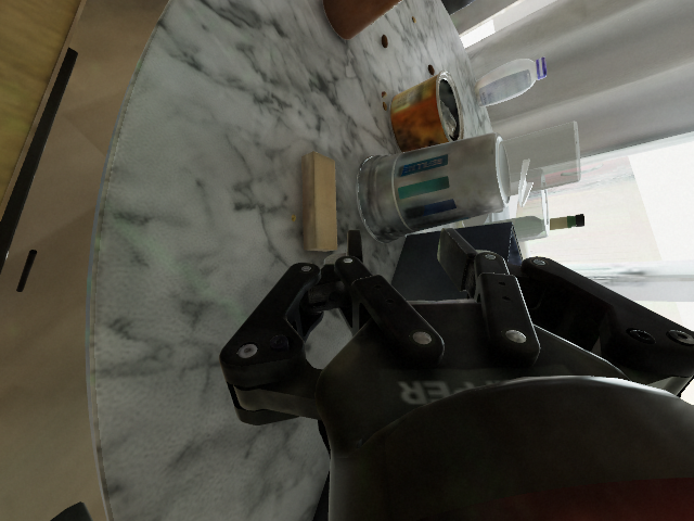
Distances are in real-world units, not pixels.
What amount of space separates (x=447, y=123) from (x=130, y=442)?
16.51 inches

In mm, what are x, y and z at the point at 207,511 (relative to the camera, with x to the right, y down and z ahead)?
(-78, 140, 154)

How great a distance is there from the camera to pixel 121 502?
12.6 cm

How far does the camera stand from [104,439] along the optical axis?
0.123 meters

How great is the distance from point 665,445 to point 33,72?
240mm

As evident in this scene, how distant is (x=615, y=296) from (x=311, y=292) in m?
0.110

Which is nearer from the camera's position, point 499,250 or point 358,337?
point 358,337

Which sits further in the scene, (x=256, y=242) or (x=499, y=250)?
(x=499, y=250)

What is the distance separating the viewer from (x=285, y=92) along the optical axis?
0.215 m

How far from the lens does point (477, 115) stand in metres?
0.667

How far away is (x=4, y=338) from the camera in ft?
1.861

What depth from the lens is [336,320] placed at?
24.4 centimetres

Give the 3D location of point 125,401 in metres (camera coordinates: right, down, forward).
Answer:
(-0.104, 0.066, 0.130)

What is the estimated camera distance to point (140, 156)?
14.0 centimetres

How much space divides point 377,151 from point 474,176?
13.0 centimetres

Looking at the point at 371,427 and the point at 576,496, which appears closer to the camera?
the point at 576,496

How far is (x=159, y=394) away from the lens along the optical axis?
0.460ft
